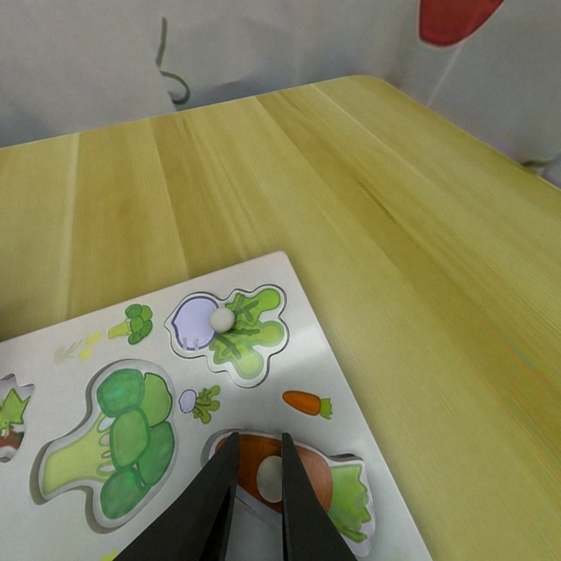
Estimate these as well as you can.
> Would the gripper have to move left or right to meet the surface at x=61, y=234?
Left
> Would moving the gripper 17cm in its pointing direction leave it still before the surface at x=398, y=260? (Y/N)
N
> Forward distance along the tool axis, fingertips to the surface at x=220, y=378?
Approximately 2.4cm
